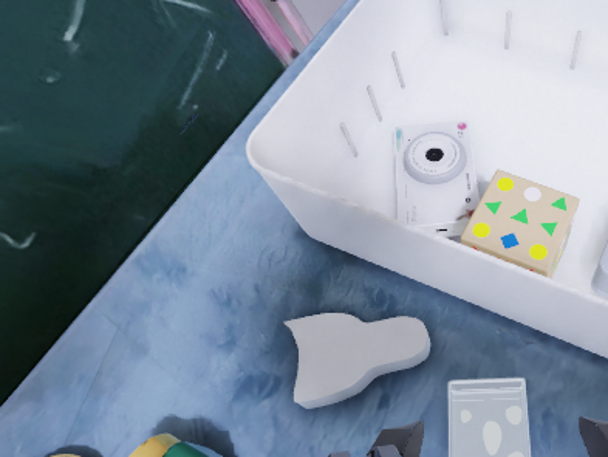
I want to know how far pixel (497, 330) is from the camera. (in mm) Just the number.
299

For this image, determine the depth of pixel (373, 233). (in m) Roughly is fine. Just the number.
0.29

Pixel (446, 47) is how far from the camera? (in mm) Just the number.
443

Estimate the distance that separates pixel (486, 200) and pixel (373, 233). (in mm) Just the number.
70

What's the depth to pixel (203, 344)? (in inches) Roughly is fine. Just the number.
14

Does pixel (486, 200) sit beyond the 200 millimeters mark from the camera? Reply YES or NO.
YES

